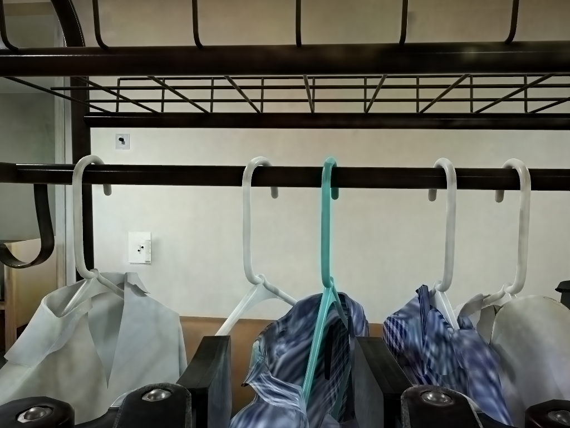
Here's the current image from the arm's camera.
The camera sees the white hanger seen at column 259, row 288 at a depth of thirty-five centimetres.
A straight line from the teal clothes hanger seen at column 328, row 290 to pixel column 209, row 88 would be nineteen centimetres long.
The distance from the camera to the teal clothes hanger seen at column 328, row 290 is thirty-four centimetres.
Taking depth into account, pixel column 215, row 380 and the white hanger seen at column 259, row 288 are twenty-six centimetres apart.
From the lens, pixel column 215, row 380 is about nine centimetres away.
